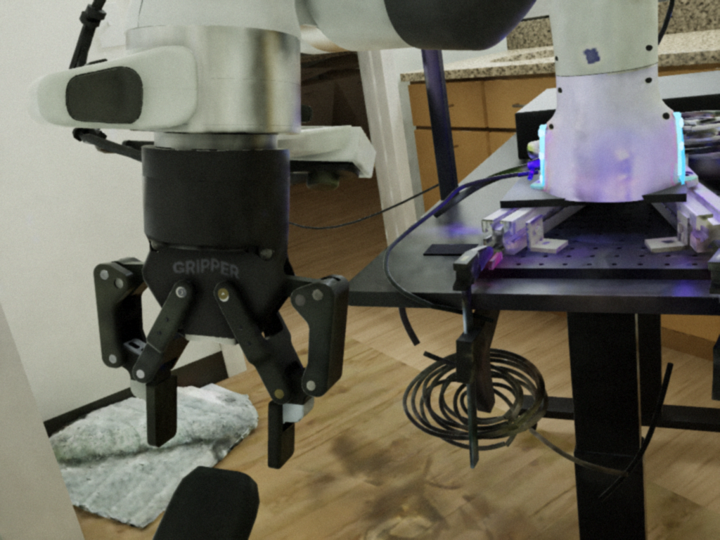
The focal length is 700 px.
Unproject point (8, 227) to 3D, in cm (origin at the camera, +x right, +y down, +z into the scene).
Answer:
(-96.4, -11.7, 190.7)

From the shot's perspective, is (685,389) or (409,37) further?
(685,389)

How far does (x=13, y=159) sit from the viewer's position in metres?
1.884

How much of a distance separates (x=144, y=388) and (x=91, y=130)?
0.508ft

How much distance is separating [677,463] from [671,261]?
1.046 m

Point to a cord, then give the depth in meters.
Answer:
(449,197), 0.913 meters

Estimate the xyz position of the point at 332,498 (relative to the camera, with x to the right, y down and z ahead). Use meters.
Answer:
(-0.066, 0.544, 1.659)

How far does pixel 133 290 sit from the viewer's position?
0.389 m

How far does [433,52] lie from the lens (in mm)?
1051

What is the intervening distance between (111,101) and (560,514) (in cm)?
142.3

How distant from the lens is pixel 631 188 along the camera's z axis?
30.12 inches

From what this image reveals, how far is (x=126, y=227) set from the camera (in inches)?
82.15

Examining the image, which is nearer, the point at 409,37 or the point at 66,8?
the point at 409,37

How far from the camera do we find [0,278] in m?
1.919

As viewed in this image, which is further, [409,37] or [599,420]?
[599,420]

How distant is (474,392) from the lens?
784 millimetres

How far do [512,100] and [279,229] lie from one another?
1.934 metres

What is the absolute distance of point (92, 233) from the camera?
203.4cm
